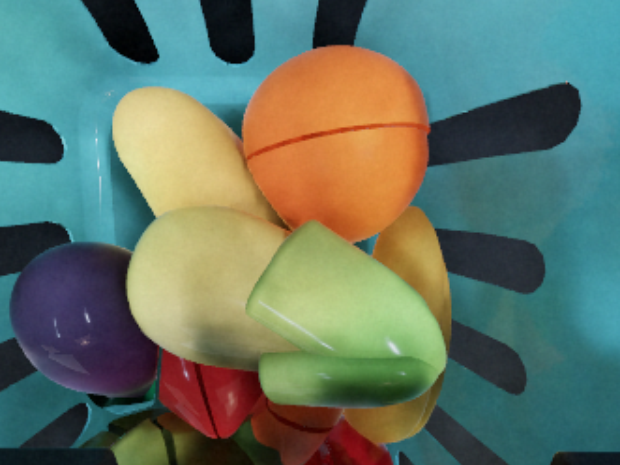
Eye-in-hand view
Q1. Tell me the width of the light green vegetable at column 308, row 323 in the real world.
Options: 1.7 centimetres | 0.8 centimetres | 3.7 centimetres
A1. 3.7 centimetres

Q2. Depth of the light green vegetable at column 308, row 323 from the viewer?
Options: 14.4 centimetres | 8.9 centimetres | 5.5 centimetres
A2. 8.9 centimetres

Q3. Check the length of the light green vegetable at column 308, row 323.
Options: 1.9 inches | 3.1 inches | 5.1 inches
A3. 3.1 inches

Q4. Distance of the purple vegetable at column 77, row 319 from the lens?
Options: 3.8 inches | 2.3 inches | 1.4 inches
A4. 3.8 inches

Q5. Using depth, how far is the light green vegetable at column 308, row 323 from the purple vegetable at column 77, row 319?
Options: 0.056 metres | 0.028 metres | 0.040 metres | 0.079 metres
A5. 0.056 metres

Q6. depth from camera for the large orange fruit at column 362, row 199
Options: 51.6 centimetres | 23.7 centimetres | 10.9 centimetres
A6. 10.9 centimetres

